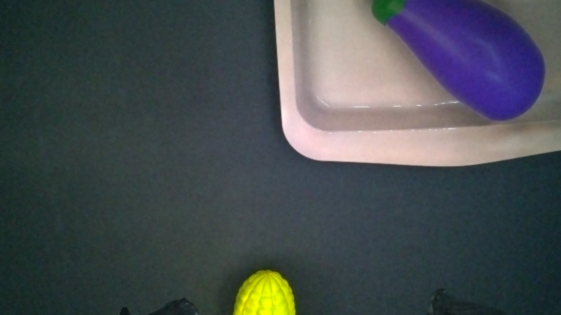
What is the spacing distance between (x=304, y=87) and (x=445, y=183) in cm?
8.0

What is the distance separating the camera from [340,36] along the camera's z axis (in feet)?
0.867

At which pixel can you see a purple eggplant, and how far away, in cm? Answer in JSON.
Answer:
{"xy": [500, 87], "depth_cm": 23.8}

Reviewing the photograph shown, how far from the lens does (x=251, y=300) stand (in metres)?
0.286

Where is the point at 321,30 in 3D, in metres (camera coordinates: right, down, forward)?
(0.016, -0.050, 0.263)

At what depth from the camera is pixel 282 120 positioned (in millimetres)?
267

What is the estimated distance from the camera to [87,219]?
0.958 feet

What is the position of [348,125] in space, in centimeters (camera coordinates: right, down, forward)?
(2.8, -1.3, 27.2)

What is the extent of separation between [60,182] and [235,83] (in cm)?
8.7

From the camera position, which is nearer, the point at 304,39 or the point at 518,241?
the point at 304,39

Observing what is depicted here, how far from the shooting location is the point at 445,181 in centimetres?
29.6

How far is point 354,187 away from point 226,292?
0.078 metres

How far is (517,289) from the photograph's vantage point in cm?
32.3

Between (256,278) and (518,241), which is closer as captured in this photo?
(256,278)

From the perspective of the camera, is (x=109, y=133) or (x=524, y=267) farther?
(x=524, y=267)

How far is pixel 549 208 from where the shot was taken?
0.305 meters

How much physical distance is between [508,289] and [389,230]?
0.070 metres

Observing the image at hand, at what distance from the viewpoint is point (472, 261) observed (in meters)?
0.314
